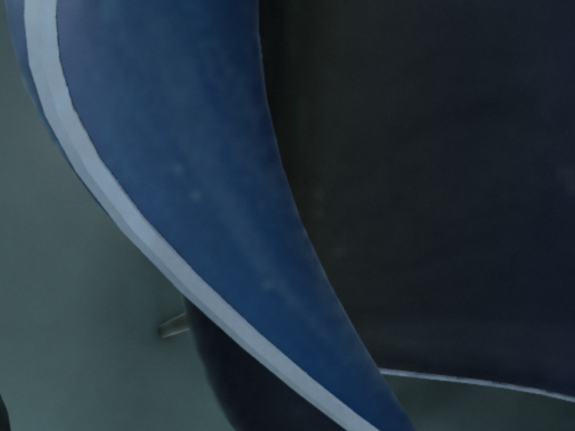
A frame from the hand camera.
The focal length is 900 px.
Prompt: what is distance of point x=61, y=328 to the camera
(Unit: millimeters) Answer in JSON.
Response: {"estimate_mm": 938}

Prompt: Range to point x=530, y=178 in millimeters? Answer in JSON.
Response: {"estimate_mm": 575}

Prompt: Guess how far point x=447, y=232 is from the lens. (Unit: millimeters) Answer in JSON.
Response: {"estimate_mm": 568}

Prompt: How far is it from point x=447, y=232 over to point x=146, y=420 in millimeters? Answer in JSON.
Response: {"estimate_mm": 495}

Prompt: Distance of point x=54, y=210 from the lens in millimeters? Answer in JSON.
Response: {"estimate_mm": 949}

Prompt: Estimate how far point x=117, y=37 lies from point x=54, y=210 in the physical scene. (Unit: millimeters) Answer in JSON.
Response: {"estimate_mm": 781}

